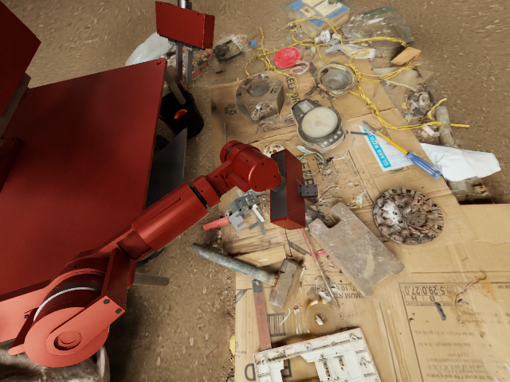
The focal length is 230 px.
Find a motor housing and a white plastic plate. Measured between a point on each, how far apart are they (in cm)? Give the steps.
Motor housing: pixel (257, 102), depth: about 72.9 cm
White plastic plate: pixel (330, 357), depth: about 48.0 cm
Offset across the image: about 64.7 cm
Depth offset = 72.9 - 48.0 = 24.9 cm
Distance = sqrt(offset across the image^2 + depth offset^2) = sqrt(64.7^2 + 24.9^2) = 69.3 cm
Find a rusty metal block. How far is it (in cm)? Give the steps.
Position in the image: (353, 241)
Edge pixels: (328, 213), (382, 279)
Span in pixels = sqrt((382 - 328)^2 + (279 - 213)^2) = 85 px
True span: about 19.2 cm
Depth = focal length * true span / span in pixels = 230 * 19.2 / 85 = 52.0 cm
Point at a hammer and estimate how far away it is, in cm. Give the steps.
Position in the image: (286, 276)
Edge pixels: (189, 249), (290, 285)
Span in pixels = sqrt((290 - 189)^2 + (285 - 249)^2) = 107 px
True span: about 26.6 cm
Depth = focal length * true span / span in pixels = 230 * 26.6 / 107 = 57.2 cm
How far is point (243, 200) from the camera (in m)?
0.671
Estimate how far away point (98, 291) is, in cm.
24.0
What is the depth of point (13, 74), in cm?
37.7
